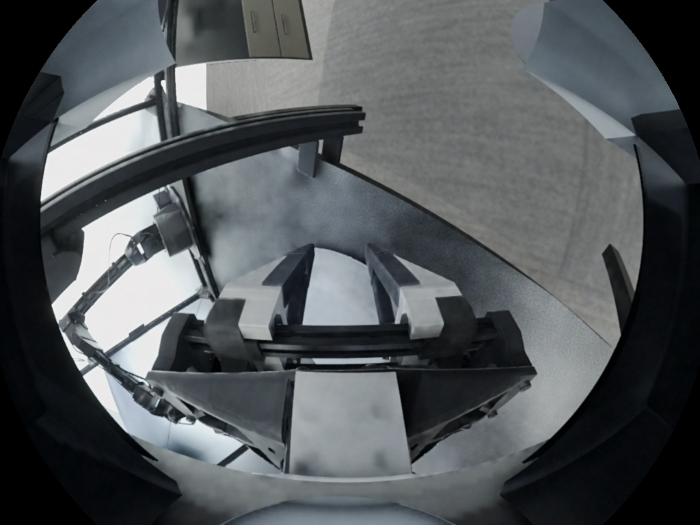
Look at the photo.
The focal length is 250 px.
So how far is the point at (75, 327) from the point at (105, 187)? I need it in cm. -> 58.0 centimeters
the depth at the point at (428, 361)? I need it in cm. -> 9.5 centimeters
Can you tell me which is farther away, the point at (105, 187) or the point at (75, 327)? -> The point at (75, 327)
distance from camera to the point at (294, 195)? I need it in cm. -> 22.4 centimeters
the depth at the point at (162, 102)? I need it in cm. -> 41.9 centimeters
